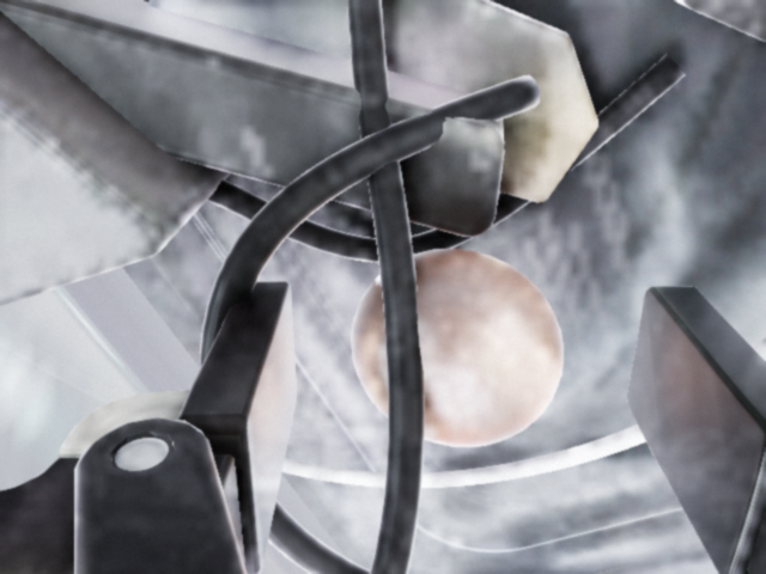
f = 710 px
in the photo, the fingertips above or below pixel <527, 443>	Above
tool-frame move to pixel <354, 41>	Left: 1.6cm / up: 4.2cm / forward: 1.1cm
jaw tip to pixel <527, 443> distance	6.3cm
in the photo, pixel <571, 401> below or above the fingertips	Below
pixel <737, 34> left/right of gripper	Right
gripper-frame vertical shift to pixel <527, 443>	Down: 4.8cm
